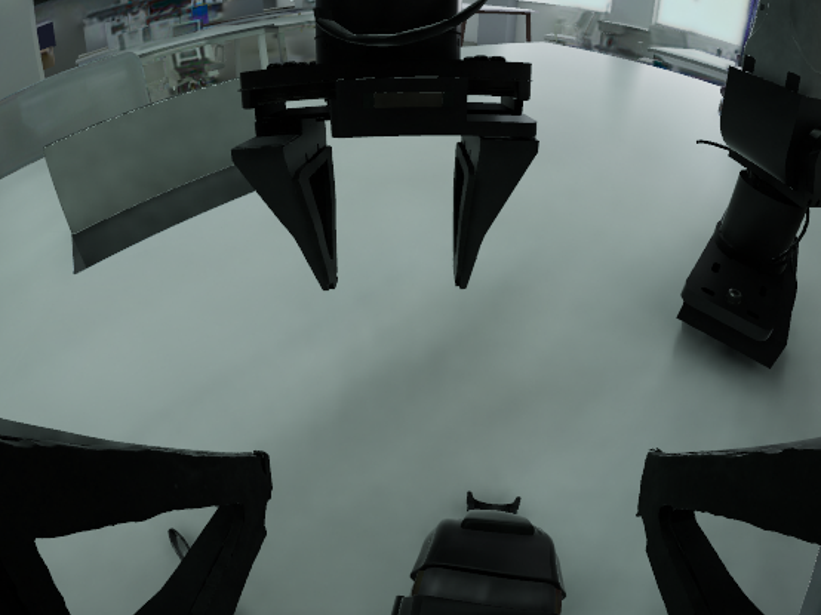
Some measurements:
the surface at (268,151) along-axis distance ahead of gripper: 0.056 m
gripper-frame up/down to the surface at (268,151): up by 0.084 m
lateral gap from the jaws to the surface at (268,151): left by 0.064 m
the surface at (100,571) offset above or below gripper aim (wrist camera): down by 0.109 m
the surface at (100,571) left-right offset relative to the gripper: left by 0.180 m
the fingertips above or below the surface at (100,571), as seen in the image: above
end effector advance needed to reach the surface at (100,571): 0.041 m
